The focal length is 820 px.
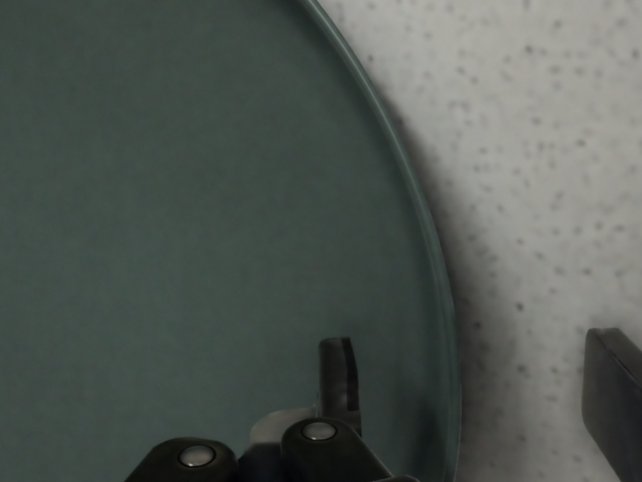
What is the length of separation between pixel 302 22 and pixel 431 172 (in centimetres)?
4.5

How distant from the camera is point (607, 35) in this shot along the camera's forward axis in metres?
0.170

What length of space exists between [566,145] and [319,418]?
8.8cm

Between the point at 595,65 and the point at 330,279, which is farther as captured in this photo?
the point at 330,279

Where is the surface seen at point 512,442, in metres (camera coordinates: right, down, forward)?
(0.047, 0.049, 0.201)

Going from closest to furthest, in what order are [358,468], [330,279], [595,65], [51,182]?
[358,468], [595,65], [330,279], [51,182]

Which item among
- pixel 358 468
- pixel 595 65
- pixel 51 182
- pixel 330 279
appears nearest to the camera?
pixel 358 468

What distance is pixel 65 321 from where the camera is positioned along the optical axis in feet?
0.781

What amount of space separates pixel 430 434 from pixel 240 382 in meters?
0.055

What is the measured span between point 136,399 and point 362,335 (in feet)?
0.251

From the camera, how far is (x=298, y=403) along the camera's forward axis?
8.40 inches

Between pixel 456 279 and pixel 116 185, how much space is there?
0.093m

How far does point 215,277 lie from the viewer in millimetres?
213

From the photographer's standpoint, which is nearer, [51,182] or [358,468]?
[358,468]

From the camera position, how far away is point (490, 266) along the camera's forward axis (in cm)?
19.2

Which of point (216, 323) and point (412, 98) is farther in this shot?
point (216, 323)

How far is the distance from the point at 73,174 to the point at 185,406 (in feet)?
0.236

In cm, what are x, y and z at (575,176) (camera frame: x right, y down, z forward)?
(5.5, -1.4, 17.9)

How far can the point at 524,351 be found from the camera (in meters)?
0.194

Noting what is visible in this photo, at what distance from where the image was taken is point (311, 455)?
11.7cm

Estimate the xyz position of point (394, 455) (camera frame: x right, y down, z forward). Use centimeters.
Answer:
(1.8, 5.4, 20.6)

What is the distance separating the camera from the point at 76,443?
0.250 m

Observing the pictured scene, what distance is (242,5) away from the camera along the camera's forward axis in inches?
7.44
